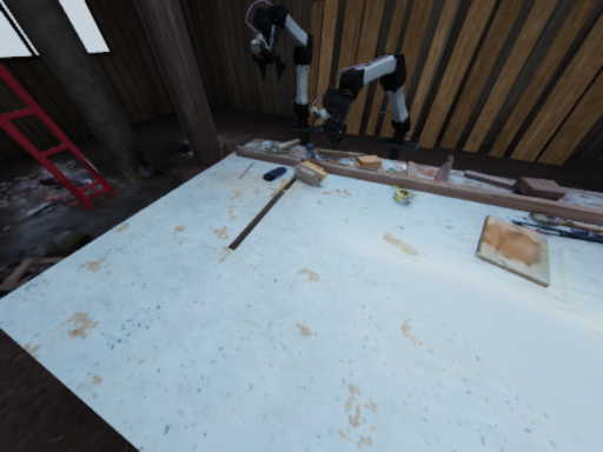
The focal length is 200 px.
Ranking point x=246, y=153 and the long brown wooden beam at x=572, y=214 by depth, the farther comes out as point x=246, y=153.
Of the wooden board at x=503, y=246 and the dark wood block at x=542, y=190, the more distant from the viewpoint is the dark wood block.
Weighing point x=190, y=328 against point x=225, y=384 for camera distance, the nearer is point x=225, y=384.
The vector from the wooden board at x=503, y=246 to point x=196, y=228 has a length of 96 centimetres.
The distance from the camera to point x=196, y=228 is 69 centimetres.
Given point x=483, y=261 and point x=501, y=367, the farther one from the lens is point x=483, y=261.
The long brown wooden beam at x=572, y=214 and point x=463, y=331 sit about 67 centimetres from each other.
